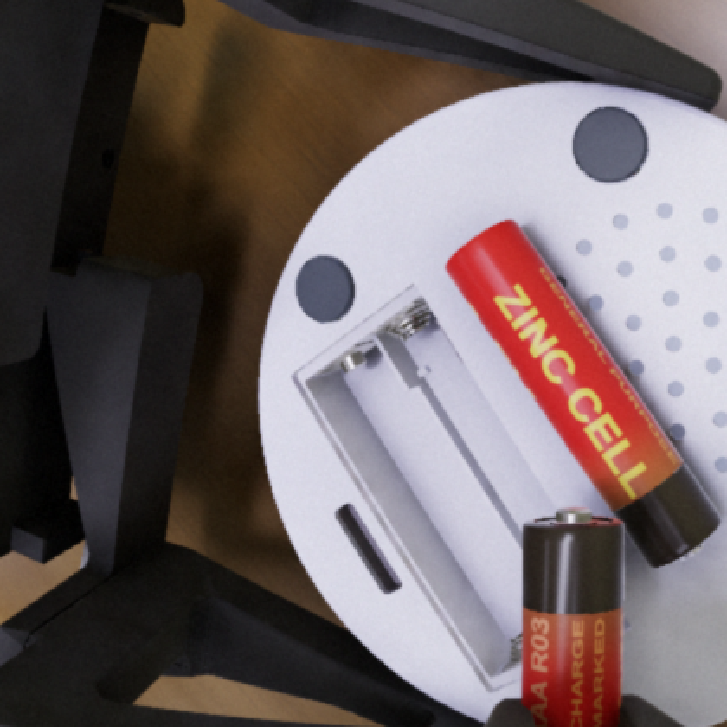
Input: What distance separates the red battery at pixel (533, 314) from the camera?
Output: roughly 97 mm
Input: I need the actual distance from the surface at (270, 59) to the red battery at pixel (533, 314), not the on-screen one.
Output: roughly 96 mm
Input: Which lies at the greater depth: the surface at (270, 265) or the surface at (314, 487)?
Output: the surface at (270, 265)
Input: Pick the nearer of the surface at (270, 59) and the surface at (141, 362).
Output: the surface at (141, 362)
Input: What's the depth to the surface at (146, 520)?
Output: roughly 156 mm
Input: Measure the surface at (127, 582) to the surface at (710, 307), straight line.
Output: roughly 104 mm
Input: quick q: the surface at (710, 307) under 50 mm from the cam?
Output: no
